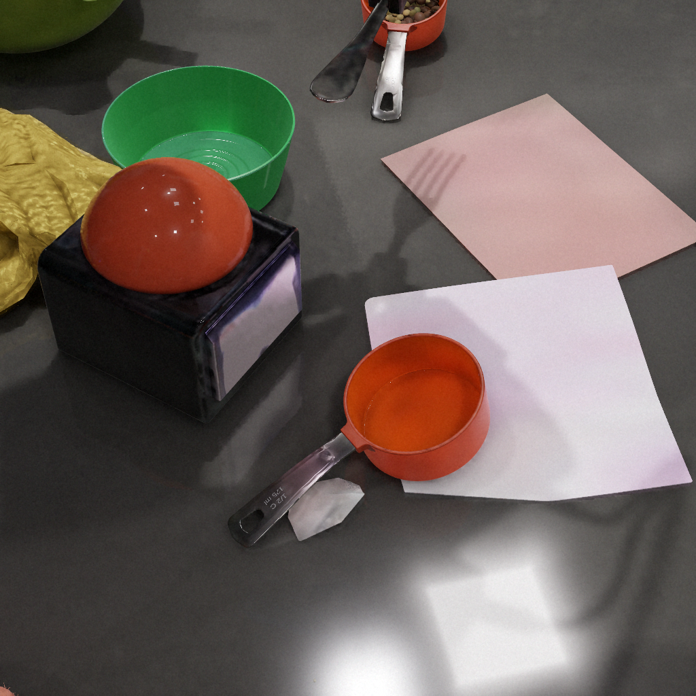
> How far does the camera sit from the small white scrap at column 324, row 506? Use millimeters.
The depth of the small white scrap at column 324, row 506 is 658 mm.
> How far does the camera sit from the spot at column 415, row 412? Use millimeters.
The depth of the spot at column 415, row 412 is 690 mm.
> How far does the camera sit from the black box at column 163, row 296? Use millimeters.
The depth of the black box at column 163, row 296 is 660 mm.
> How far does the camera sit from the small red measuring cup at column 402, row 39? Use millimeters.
The depth of the small red measuring cup at column 402, row 39 is 897 mm.
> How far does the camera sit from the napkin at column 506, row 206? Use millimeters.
The depth of the napkin at column 506, row 206 is 816 mm.
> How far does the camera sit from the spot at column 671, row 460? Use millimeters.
The depth of the spot at column 671, row 460 is 681 mm.
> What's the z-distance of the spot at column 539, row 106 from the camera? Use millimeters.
Judging by eye, the spot at column 539, row 106 is 885 mm from the camera.
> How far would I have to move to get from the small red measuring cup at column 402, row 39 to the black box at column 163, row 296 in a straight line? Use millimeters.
The black box at column 163, row 296 lies at a distance from the small red measuring cup at column 402, row 39 of about 329 mm.
